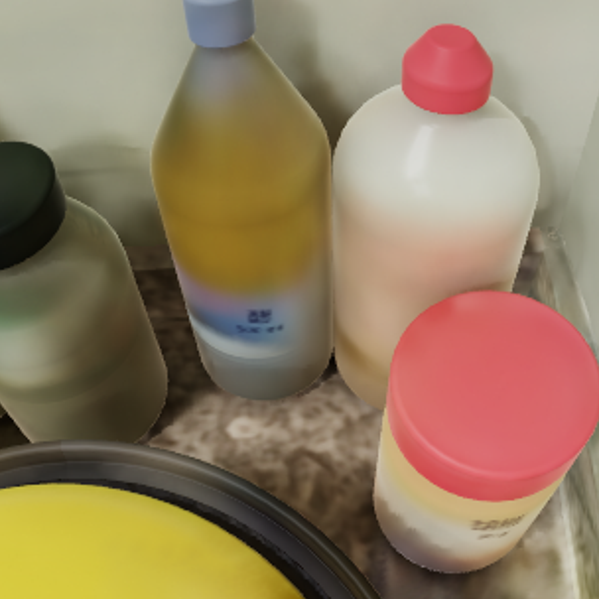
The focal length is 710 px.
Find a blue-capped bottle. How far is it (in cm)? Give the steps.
Location: (247, 233)
Edges: (154, 188), (330, 183)
Apparent size = √((330 - 154)² + (188 - 183)²) = 176 px
True size ≈ 6.5 cm
Distance = focal length · true size / apparent size = 710 · 6.5 / 176 = 26.2 cm
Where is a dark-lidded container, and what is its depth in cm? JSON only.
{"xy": [66, 274], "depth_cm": 25.7}
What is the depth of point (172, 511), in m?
0.21
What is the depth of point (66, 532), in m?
0.20
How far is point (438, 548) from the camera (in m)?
0.26
